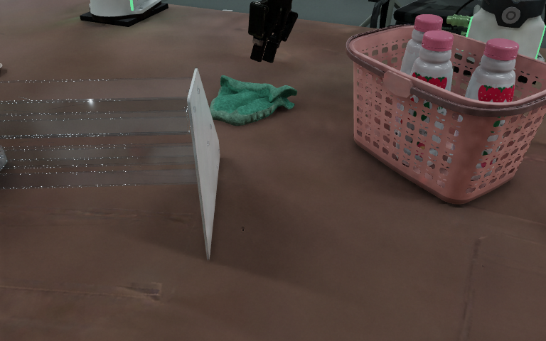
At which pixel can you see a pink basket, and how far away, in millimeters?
[504, 170], 654 millimeters

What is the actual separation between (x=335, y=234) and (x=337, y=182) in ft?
0.39

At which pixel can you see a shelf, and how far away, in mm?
(172, 150), 574 mm

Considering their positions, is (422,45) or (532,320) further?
(422,45)

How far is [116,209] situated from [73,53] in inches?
26.27

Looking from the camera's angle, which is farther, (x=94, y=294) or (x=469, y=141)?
(x=469, y=141)

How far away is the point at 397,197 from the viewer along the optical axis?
675mm

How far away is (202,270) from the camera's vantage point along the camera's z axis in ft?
1.84

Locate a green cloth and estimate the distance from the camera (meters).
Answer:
[259, 97], 0.901 meters

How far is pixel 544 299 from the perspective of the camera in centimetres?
52.2

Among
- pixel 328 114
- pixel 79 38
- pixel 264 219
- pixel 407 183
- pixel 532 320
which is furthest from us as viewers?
pixel 79 38

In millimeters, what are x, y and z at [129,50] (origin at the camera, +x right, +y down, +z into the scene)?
(-359, -302, 1176)

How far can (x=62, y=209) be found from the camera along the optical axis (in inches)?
25.87

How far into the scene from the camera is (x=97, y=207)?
0.66 meters

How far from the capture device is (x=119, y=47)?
119.4 cm

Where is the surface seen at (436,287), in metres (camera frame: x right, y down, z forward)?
(0.187, 0.134, 0.538)

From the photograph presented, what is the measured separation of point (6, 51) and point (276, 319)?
1.05m

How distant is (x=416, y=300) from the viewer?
522 millimetres

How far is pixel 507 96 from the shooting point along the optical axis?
2.046ft

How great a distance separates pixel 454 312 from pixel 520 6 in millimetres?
700
